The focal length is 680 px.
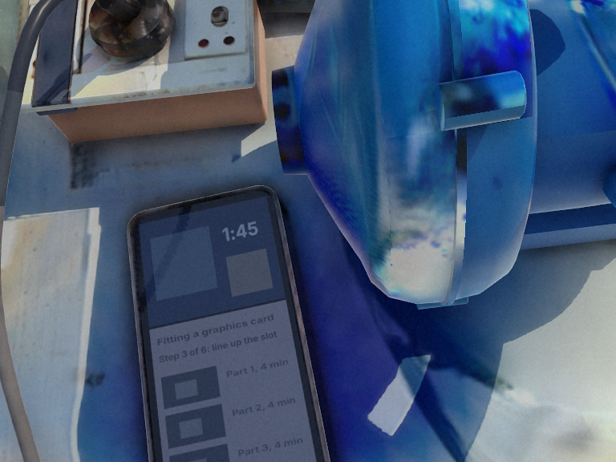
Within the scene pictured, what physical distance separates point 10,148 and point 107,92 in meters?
0.07

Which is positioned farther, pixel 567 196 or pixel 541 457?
pixel 541 457

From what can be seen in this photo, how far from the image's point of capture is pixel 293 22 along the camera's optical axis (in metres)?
0.38

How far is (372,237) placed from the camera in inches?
8.51

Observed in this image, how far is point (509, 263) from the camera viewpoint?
0.23 meters

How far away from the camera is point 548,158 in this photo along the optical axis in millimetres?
246

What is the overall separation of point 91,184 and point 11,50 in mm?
101

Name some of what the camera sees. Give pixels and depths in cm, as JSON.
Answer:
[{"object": "smartphone", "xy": [228, 346], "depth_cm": 30.1}]

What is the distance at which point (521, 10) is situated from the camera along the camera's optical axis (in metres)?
0.19

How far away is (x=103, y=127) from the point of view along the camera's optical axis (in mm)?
348

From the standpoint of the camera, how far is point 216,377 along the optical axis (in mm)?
296

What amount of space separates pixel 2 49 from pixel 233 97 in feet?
0.46

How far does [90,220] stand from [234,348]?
0.10m

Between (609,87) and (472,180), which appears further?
(609,87)

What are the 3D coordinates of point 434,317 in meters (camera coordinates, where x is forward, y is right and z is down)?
(0.309, 0.057, 0.039)

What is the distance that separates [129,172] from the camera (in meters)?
0.35

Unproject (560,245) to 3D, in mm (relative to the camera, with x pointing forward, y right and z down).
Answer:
(315, 117, 6)

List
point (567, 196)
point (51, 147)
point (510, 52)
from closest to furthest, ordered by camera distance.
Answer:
point (510, 52), point (567, 196), point (51, 147)
